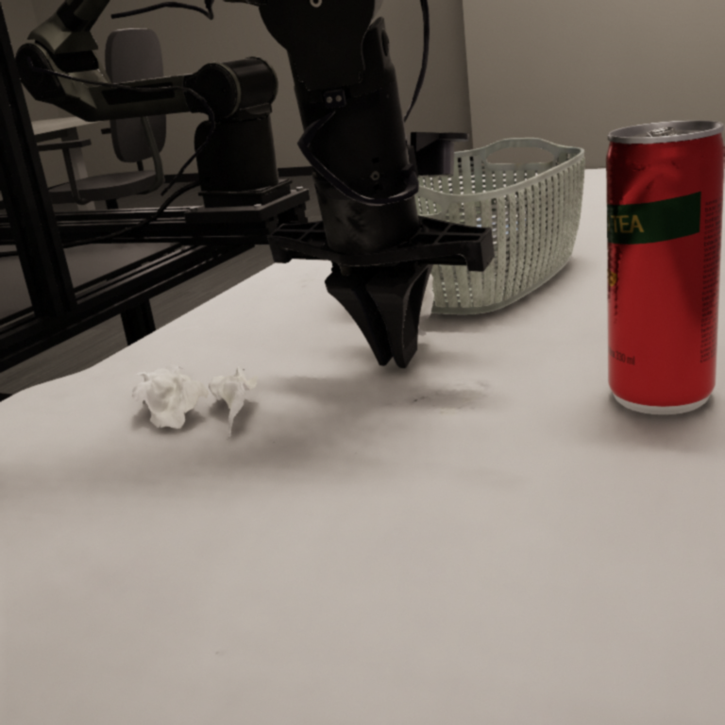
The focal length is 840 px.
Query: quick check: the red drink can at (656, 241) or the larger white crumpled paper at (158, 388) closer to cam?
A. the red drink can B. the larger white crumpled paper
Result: A. the red drink can
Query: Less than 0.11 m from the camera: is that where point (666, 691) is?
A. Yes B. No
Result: B. No
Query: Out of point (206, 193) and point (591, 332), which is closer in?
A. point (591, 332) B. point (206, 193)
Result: A. point (591, 332)
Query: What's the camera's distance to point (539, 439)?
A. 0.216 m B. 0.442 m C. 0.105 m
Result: B. 0.442 m
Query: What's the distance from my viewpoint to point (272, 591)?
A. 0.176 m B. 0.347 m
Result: B. 0.347 m
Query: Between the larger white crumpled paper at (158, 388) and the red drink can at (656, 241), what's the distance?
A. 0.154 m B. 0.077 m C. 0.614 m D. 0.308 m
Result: D. 0.308 m
